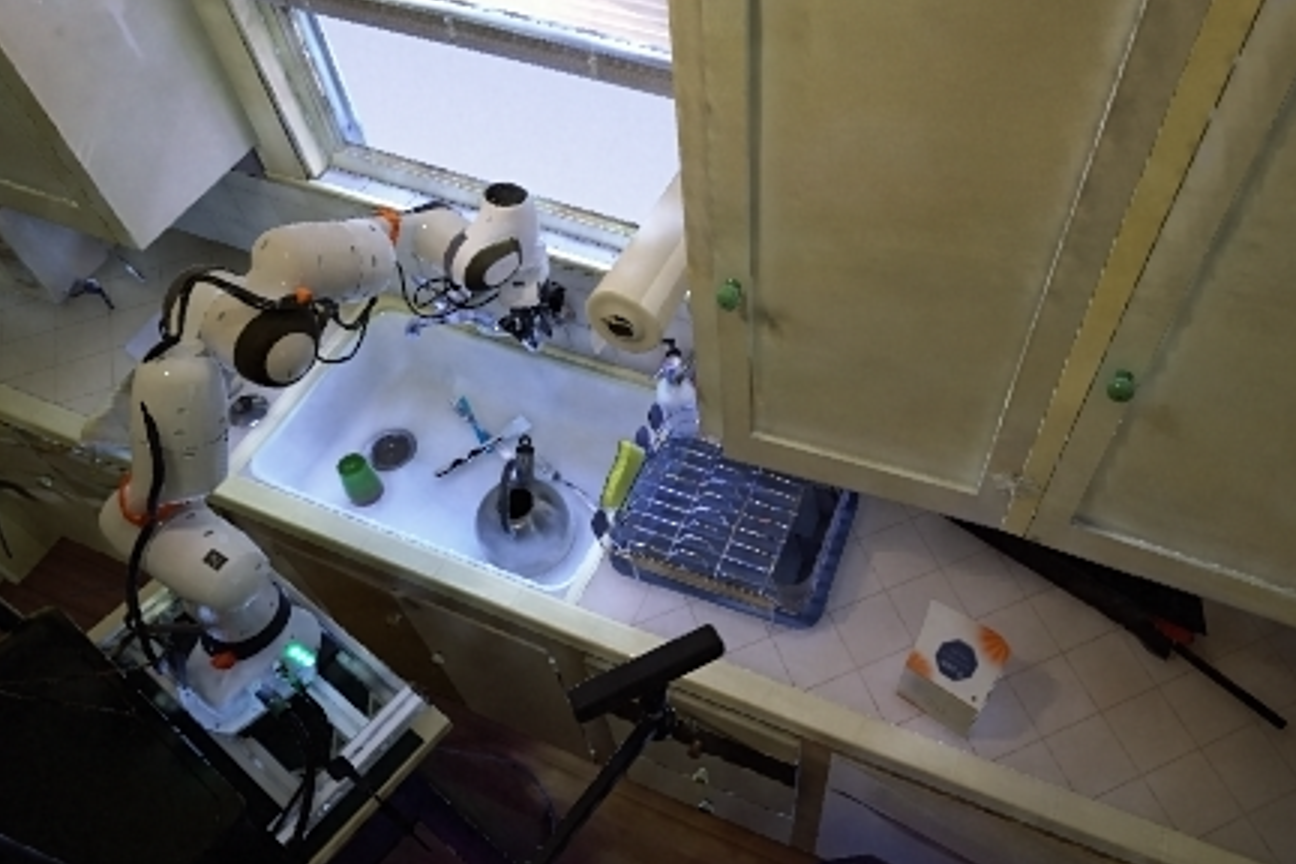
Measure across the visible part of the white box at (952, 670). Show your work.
True span ≈ 13.2 cm
Opposite edges: (912, 648), (992, 692)
Apparent span = √((992 - 912)² + (692 - 648)²) = 91 px
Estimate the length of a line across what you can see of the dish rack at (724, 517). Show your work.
True span ≈ 41.4 cm
Opposite edges: (634, 480), (833, 579)
Apparent span = √((833 - 634)² + (579 - 480)²) = 222 px
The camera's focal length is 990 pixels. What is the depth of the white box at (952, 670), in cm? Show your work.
Distance from the camera = focal length · true span / apparent span = 990 · 13.2 / 91 = 143.6 cm
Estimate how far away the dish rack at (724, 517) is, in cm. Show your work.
Distance from the camera = focal length · true span / apparent span = 990 · 41.4 / 222 = 184.6 cm
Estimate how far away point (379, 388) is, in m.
2.226
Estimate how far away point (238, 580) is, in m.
1.294
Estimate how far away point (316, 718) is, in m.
1.600
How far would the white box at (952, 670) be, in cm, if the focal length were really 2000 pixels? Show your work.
Distance from the camera = focal length · true span / apparent span = 2000 · 13.2 / 91 = 290.1 cm
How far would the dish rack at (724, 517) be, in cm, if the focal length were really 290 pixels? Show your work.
Distance from the camera = focal length · true span / apparent span = 290 · 41.4 / 222 = 54.1 cm
